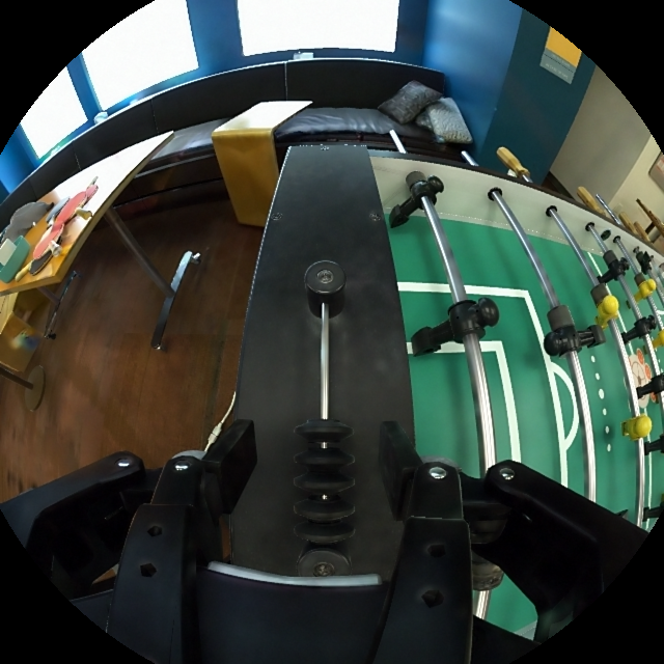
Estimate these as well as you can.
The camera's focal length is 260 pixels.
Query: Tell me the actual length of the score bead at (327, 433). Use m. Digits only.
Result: 0.030
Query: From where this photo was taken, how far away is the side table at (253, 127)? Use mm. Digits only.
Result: 875
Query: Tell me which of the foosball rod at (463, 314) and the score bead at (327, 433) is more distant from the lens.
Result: foosball rod
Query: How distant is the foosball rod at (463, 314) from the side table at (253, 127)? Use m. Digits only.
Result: 1.218
